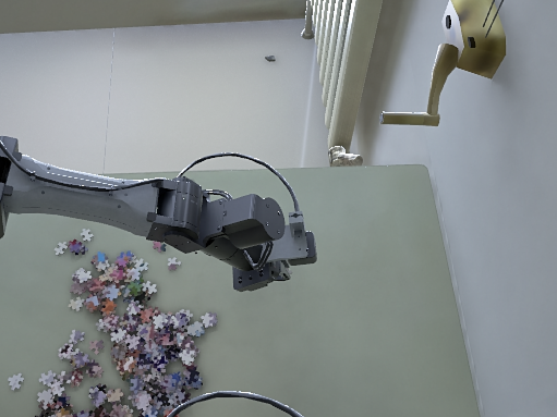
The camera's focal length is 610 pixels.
Query: Can you tell me which is farther away, the spot at <122, 201> or the spot at <402, 379>?
Result: spot at <402, 379>
Query: Estimate the real-world distance between the spot at <122, 201> and the spot at <156, 245>. Use centimetres. Just the number.
Result: 32.6
Query: If I'm looking through this camera, how far away is the spot at <428, 303>? Use centimetres. Just the number.
Result: 102.8
Query: At what distance from the camera does the spot at <47, 339> appear? Use centimetres. Just the number.
Result: 97.6
Query: How far apart are the spot at <47, 339> and the spot at <406, 244> in real space, point to point? Use centimetres. Just the number.
Result: 62.6
Query: Determine whether the spot at <406, 244> is located at a distance greater than 200 centimeters from the camera.
Result: No
Query: Less than 200 centimeters between the lens and the spot at <156, 245>?
Result: Yes
Query: What's the range from the camera to the spot at <100, 323>? Use centimetres. Just the number.
Result: 98.1
